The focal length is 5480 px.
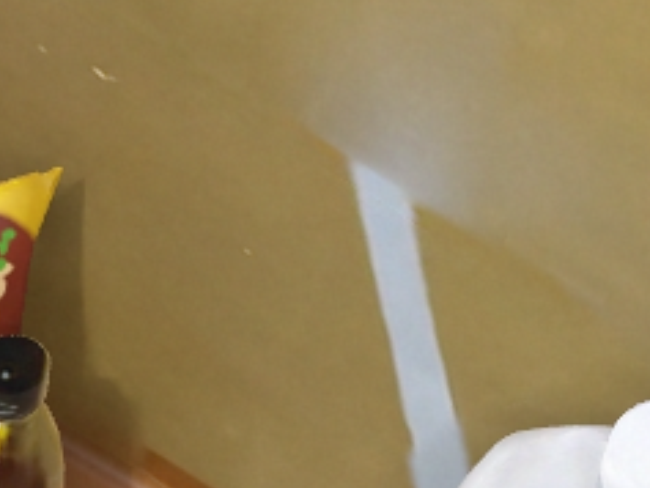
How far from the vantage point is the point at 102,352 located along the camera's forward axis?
2.44 metres

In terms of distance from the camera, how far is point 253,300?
2.33m

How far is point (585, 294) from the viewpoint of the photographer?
2.19m

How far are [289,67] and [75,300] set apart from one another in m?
0.26

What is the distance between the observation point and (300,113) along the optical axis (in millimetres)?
2213

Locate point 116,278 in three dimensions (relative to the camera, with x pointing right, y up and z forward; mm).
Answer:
(-91, -15, 2386)

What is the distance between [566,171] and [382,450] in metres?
0.27

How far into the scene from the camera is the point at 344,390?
2347mm

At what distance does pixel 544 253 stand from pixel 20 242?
0.24m

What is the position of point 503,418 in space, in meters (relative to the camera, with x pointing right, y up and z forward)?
(0.074, -0.073, 2.292)

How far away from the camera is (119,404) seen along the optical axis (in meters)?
2.46

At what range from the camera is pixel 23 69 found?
2.31 meters

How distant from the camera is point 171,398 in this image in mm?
2434

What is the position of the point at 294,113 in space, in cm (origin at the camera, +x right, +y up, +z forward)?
(-1.2, 5.3, 221.5)

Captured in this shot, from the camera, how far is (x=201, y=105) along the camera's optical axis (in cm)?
224.9
